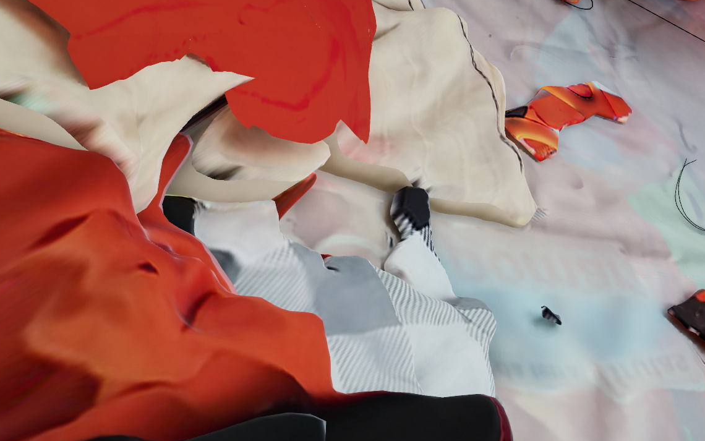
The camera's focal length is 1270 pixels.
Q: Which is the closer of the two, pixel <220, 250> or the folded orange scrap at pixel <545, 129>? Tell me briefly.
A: Pixel <220, 250> sits closer.
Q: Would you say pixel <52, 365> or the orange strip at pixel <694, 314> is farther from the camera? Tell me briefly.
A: I'd go with the orange strip at pixel <694, 314>.
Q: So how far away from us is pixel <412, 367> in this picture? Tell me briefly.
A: About 36.9 centimeters from the camera.
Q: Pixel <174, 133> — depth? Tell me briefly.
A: About 32.4 centimeters.
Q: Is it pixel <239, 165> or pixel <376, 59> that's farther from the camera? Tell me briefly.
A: Pixel <376, 59> lies farther out.
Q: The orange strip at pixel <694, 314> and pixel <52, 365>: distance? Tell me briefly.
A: I'd say 28.2 centimeters.
